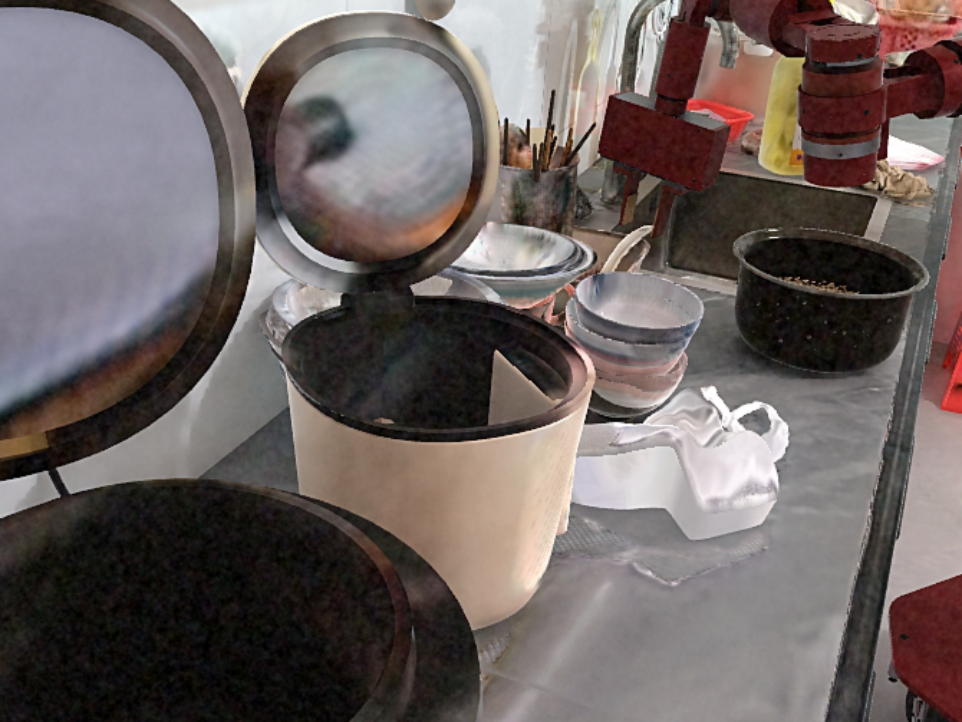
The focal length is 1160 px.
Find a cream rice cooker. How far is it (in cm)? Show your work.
Location: (398, 109)
Edges: (373, 10), (481, 628)
Size in pixels = √((481 − 373)² + (628 − 10)²) = 627 px
Physical size ≈ 45.9 cm
Distance = focal length × physical size ÷ size in pixels = 1160 × 45.9 ÷ 627 = 84.9 cm
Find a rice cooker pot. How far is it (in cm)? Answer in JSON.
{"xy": [865, 290], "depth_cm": 137.3}
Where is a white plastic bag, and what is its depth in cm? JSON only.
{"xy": [724, 491], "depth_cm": 97.3}
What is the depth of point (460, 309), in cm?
93.2
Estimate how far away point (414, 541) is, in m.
0.781
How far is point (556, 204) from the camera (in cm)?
135.1
